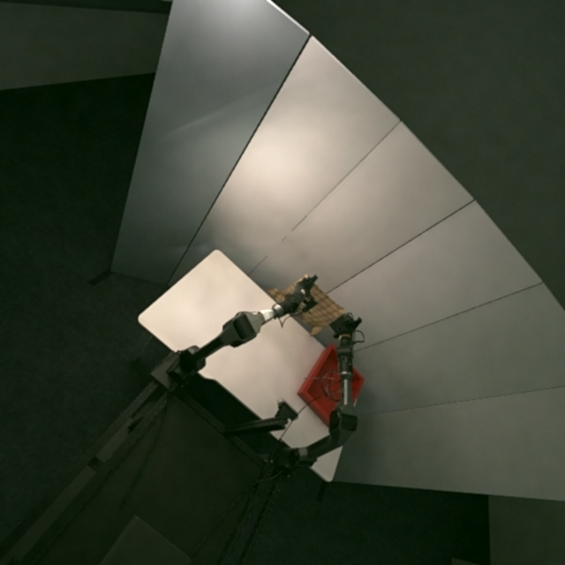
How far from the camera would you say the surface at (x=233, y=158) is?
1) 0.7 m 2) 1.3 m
2
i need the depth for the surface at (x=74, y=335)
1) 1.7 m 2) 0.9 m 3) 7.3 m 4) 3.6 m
1
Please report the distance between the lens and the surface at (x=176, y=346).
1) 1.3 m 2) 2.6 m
1
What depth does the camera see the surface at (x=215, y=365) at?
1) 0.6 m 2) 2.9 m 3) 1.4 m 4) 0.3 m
3
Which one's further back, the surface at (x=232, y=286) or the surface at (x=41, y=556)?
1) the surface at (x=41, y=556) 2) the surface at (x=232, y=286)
2
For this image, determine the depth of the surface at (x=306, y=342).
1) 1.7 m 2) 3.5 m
1
